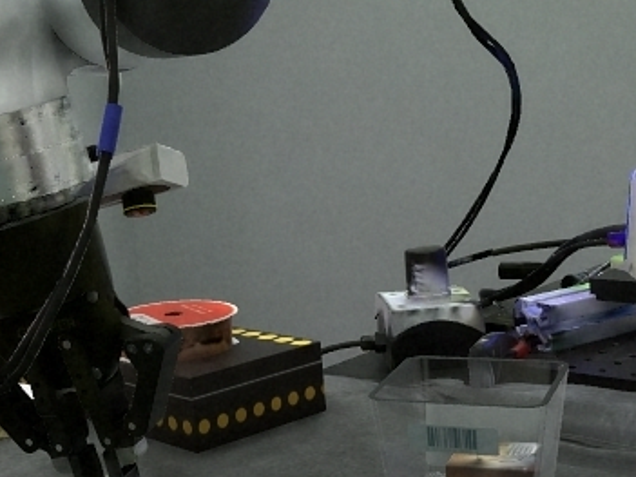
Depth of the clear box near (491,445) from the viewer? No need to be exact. 71 cm
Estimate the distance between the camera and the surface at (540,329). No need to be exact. 106 cm
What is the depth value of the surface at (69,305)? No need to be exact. 66 cm
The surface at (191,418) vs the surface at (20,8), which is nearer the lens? the surface at (20,8)
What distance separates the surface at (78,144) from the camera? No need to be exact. 66 cm
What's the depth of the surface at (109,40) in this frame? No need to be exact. 57 cm
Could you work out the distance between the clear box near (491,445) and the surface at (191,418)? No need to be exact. 25 cm
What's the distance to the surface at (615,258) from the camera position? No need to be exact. 111 cm
